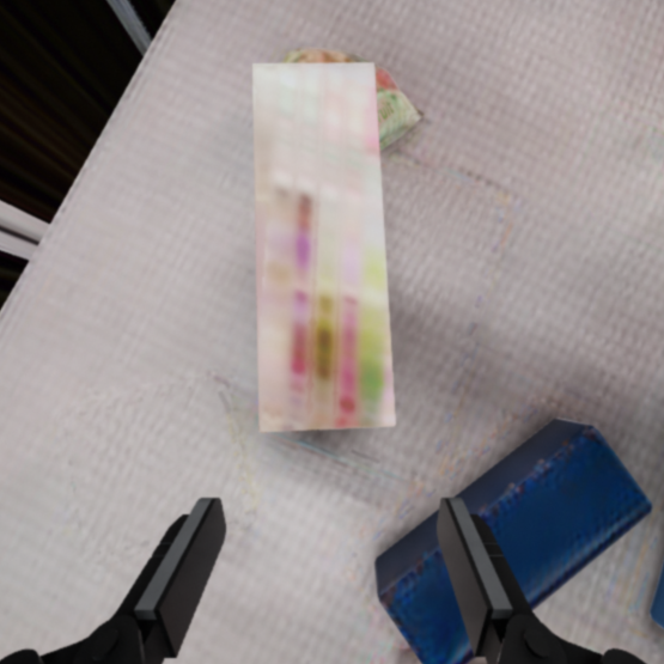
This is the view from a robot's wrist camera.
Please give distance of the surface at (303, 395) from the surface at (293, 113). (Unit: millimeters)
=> about 111 mm
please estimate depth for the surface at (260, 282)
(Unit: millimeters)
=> about 109 mm
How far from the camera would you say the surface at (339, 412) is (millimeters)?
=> about 101 mm
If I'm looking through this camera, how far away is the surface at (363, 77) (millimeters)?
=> about 120 mm
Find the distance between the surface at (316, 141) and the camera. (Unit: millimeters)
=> about 117 mm
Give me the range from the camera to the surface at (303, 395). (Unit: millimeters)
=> about 103 mm
